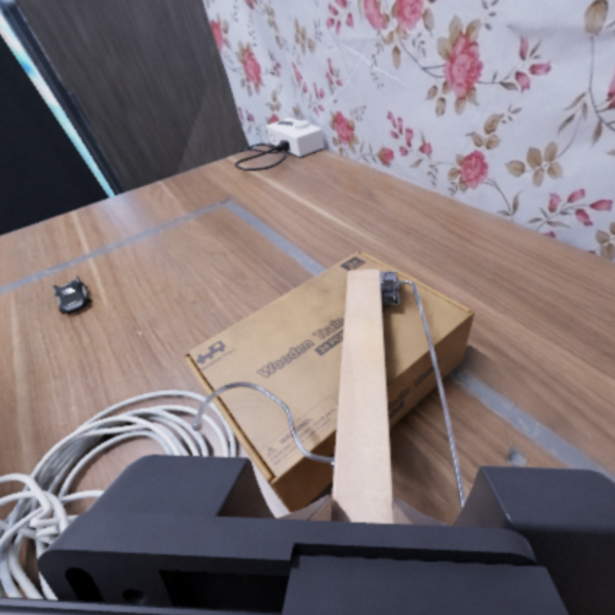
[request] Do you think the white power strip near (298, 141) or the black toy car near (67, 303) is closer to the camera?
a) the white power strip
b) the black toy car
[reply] b)
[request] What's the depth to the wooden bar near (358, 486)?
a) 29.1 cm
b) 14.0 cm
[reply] b)
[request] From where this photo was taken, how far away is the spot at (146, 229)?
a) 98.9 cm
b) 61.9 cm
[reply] b)
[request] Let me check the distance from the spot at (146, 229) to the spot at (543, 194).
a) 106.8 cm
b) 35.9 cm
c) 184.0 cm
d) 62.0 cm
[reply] d)
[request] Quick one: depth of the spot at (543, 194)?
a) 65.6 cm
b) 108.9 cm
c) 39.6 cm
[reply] c)
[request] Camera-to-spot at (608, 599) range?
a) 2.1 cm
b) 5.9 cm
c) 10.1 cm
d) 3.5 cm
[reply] d)
